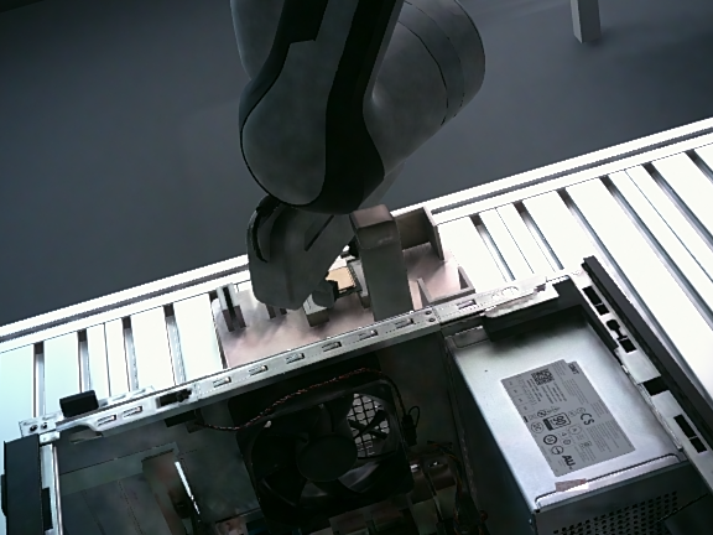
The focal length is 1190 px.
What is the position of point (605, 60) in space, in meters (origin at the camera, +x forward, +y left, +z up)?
(2.805, -0.582, 0.484)

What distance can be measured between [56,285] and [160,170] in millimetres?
434

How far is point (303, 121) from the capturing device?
686 mm

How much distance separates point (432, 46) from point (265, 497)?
11.59 inches

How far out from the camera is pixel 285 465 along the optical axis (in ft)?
2.287

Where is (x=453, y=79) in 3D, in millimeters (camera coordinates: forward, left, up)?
(753, -61, 118)

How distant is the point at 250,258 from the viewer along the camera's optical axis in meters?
0.856

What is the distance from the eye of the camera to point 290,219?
0.841 metres

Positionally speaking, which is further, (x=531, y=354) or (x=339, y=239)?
(x=339, y=239)

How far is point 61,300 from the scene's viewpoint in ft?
8.097

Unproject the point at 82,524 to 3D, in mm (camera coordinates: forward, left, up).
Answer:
(723, 168, -157)

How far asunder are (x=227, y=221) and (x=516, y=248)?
1628 millimetres

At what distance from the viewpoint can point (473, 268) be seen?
1000 mm

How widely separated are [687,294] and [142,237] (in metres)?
1.808

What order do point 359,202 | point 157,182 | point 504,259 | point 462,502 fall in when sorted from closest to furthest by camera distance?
1. point 359,202
2. point 462,502
3. point 504,259
4. point 157,182

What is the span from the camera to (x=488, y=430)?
63.7 cm

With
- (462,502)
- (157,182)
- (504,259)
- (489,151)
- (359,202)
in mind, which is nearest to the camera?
(359,202)

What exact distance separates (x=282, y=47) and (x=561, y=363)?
0.774 feet

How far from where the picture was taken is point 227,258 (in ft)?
8.109

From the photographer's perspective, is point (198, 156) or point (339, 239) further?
point (198, 156)

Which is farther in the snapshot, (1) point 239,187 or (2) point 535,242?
(1) point 239,187

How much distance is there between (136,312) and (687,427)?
569 mm

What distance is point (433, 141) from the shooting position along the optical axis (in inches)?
105.15
